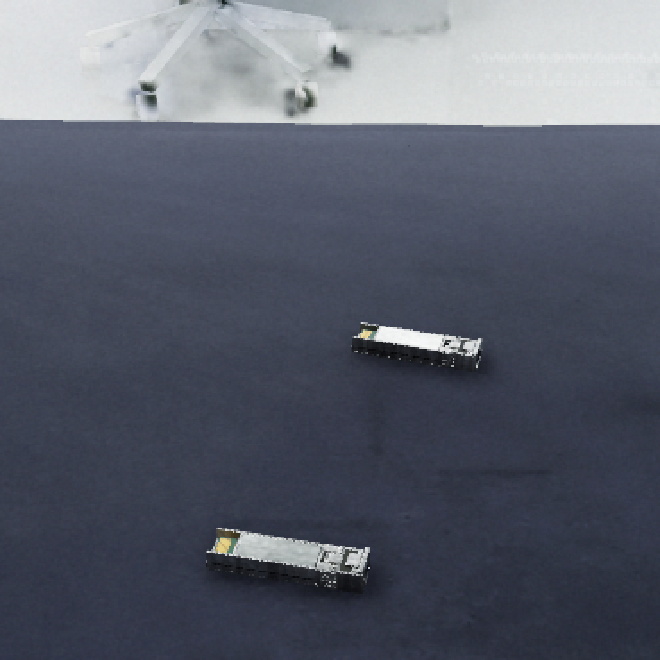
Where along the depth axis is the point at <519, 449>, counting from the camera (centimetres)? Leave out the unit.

51

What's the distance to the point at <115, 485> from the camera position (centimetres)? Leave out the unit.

49

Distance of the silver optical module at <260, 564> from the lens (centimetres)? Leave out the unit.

44

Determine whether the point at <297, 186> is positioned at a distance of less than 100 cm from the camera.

Yes.

